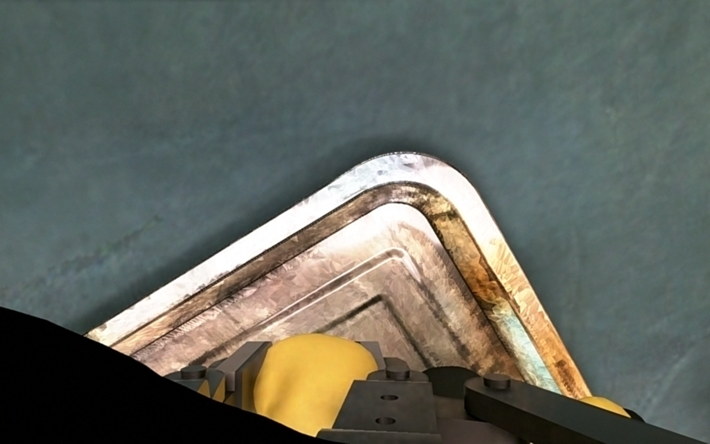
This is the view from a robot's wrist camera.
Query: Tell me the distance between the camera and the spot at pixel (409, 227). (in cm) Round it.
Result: 21 cm
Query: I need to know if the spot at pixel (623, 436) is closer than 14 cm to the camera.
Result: yes
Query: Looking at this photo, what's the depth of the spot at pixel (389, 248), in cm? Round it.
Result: 21 cm
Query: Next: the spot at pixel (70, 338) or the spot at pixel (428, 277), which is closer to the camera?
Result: the spot at pixel (70, 338)
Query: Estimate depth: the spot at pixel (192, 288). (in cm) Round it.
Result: 20 cm
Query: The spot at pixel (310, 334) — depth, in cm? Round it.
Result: 11 cm
